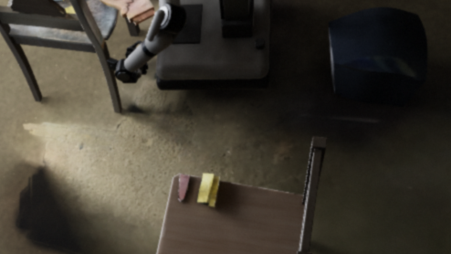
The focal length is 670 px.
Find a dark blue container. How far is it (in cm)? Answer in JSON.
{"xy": [367, 56], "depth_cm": 257.2}
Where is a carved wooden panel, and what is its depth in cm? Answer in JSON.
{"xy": [133, 2], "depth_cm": 265.2}
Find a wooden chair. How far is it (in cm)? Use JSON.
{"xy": [192, 248], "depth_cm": 228.7}
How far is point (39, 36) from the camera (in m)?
2.700
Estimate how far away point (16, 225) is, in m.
2.943
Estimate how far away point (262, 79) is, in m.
2.845
